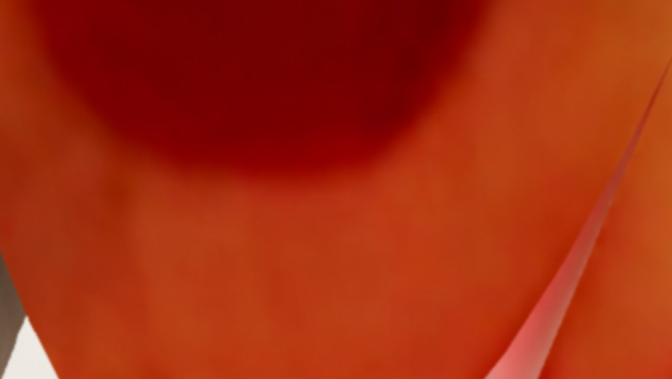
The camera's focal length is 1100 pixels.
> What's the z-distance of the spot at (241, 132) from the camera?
The camera is 9.3 cm from the spot at (241, 132).
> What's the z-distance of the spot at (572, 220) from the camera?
The camera is 9.2 cm from the spot at (572, 220).
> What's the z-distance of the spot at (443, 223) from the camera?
The camera is 9.4 cm from the spot at (443, 223).
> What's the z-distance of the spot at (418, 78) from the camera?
The camera is 9.0 cm from the spot at (418, 78).
